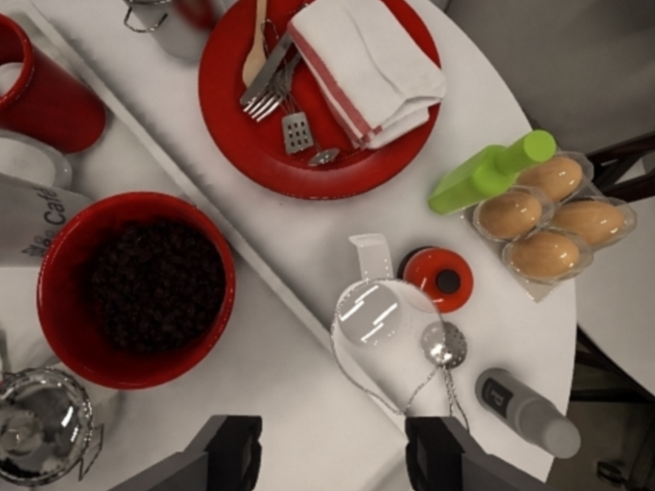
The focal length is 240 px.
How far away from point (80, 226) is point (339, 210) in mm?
234

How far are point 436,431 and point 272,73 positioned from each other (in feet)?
1.05

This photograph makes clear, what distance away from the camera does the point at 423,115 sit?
23.6 centimetres

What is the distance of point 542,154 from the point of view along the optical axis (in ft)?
0.48

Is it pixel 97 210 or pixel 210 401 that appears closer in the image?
pixel 97 210

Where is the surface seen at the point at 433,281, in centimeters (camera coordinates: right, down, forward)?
(9.9, 3.3, 22.4)

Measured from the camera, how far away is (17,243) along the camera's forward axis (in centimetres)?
19.2

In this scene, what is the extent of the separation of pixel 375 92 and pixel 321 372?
0.29 meters

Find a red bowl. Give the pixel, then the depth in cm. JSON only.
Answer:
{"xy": [77, 319], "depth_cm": 21.5}

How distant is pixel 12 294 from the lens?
25.6 cm

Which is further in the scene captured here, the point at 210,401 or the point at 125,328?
the point at 210,401

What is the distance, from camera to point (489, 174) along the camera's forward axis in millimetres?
177

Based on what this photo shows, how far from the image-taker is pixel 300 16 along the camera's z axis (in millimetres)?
242

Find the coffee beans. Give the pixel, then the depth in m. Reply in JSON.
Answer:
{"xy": [210, 278], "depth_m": 0.226}

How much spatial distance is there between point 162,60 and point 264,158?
181mm

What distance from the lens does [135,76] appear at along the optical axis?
0.28m

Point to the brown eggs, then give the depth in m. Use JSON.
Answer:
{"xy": [543, 205], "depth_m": 0.194}

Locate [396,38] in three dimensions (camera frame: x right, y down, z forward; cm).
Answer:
(6.9, -20.6, 23.9)

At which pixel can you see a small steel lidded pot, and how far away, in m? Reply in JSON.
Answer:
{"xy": [98, 421], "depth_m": 0.220}

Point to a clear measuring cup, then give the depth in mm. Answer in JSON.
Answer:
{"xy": [390, 333], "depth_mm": 253}

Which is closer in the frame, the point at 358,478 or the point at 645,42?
the point at 358,478

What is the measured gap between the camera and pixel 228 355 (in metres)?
0.25

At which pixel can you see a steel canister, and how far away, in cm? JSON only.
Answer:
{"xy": [180, 18], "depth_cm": 23.5}
